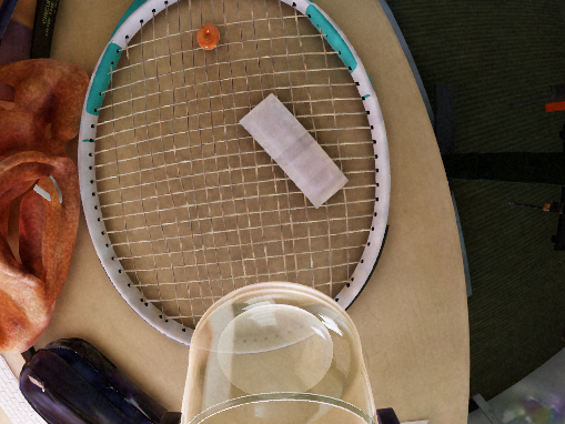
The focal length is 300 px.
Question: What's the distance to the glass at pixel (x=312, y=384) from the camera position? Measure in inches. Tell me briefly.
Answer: The glass at pixel (x=312, y=384) lies at roughly 3.2 in from the camera.

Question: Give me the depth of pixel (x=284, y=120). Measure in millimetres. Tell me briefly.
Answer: Pixel (x=284, y=120) sits 233 mm from the camera.

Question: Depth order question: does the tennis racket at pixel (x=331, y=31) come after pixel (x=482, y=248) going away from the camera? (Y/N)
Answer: N

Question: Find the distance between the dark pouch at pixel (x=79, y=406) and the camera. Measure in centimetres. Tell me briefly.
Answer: Measured from the camera, the dark pouch at pixel (x=79, y=406) is 23.0 cm away.

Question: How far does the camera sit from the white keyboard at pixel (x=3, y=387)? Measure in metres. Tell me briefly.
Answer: In this image, the depth of the white keyboard at pixel (x=3, y=387) is roughly 0.256 m.

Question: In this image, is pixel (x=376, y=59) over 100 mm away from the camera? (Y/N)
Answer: Y

